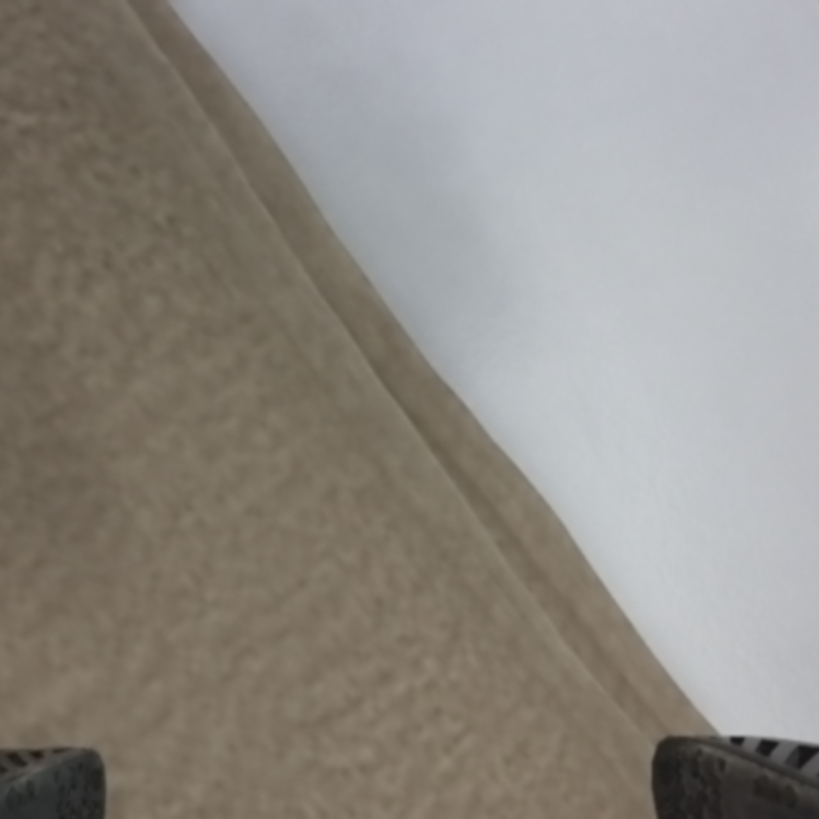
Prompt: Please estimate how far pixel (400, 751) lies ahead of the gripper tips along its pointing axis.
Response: 5.4 cm

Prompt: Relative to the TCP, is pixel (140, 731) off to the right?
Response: no

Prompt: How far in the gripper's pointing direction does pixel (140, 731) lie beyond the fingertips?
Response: 3.8 cm

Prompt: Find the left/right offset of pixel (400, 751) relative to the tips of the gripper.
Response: right 0.7 cm

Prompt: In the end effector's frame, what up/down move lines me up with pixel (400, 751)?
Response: down 1.6 cm

